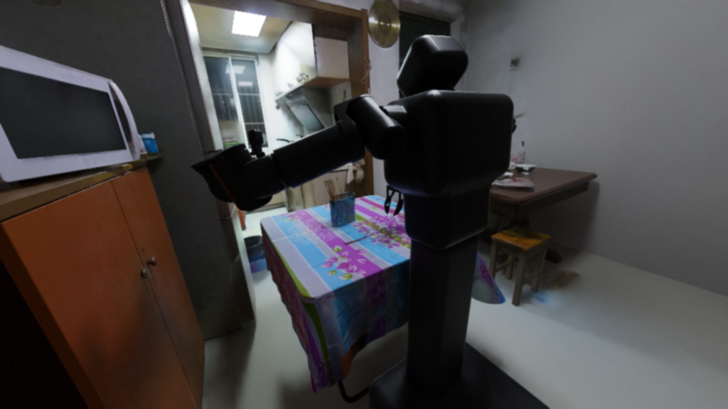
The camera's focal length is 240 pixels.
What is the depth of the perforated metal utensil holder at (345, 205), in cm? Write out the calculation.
Real size: about 17.2 cm
Opposite edges: (341, 193), (343, 226)
Size in pixels = sqrt((343 - 341)^2 + (226 - 193)^2) = 33 px
Depth = focal length * real size / size in pixels = 240 * 17.2 / 33 = 125.1 cm
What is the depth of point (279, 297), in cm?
176.1
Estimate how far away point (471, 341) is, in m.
1.32
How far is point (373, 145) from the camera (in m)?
0.48
